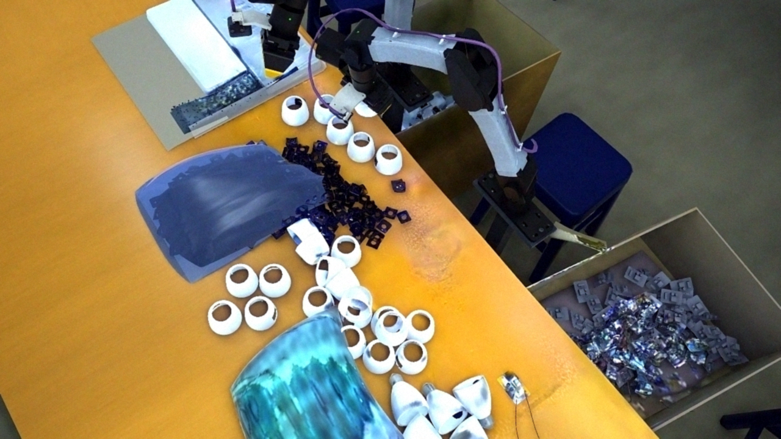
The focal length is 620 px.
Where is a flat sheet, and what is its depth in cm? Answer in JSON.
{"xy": [125, 47], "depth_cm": 160.4}
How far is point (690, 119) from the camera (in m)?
2.541
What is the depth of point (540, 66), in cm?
179.2
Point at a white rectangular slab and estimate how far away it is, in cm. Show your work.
Location: (198, 41)
Opposite edges: (176, 57), (214, 28)
Size in pixels = √((214 - 176)² + (57 - 28)²) = 48 px
Real size ≈ 12.7 cm
Distance from the camera = focal length × real size / size in pixels = 620 × 12.7 / 48 = 164.0 cm
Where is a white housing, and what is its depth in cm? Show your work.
Location: (410, 370)
Opposite edges: (411, 339), (411, 374)
Size in pixels = 374 - 339 = 35 px
Real size ≈ 7.1 cm
Distance from the camera = focal length × real size / size in pixels = 620 × 7.1 / 35 = 125.8 cm
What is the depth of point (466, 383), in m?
1.266
